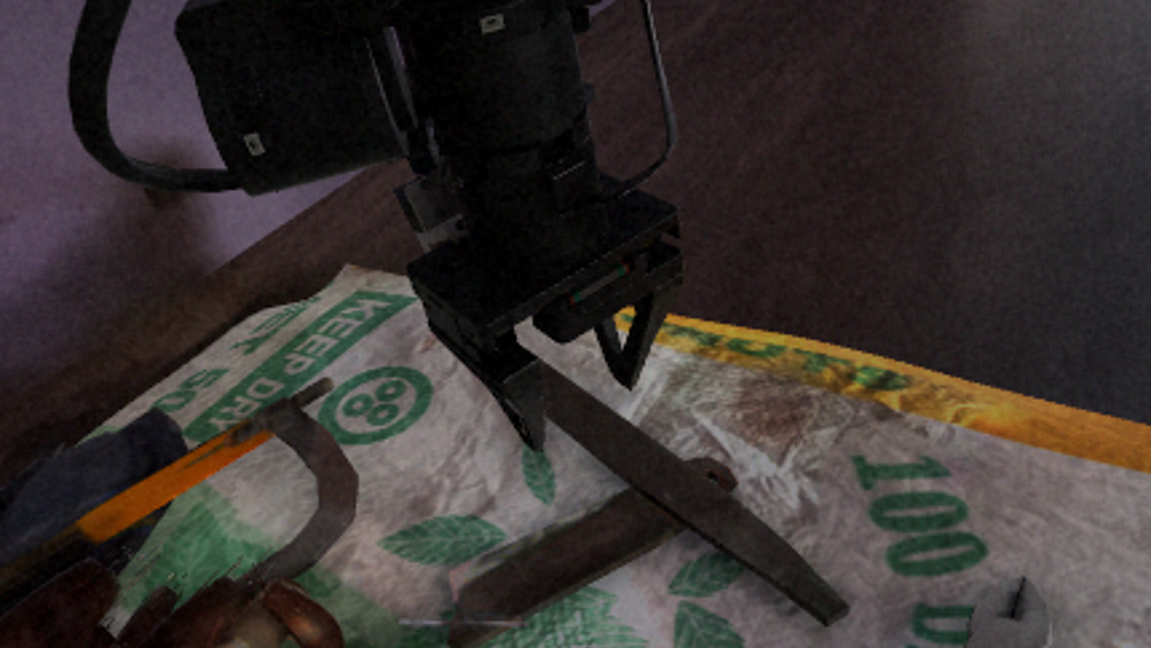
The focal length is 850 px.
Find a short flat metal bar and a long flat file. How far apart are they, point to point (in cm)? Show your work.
Short flat metal bar: pixel (566, 560), depth ≈ 35.8 cm
Long flat file: pixel (681, 499), depth ≈ 36.2 cm
Difference across the image ≈ 5.5 cm
Depth difference = 36.2 - 35.8 = 0.4 cm
Distance = √(difference across the image² + depth difference²) = √(5.5² + 0.4²) = 5.5 cm
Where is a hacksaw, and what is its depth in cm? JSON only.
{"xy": [333, 464], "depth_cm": 43.1}
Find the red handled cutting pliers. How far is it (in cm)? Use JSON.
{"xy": [1010, 643], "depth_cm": 28.0}
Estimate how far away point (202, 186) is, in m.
0.33
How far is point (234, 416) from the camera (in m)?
0.48
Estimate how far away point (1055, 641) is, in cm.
28.8
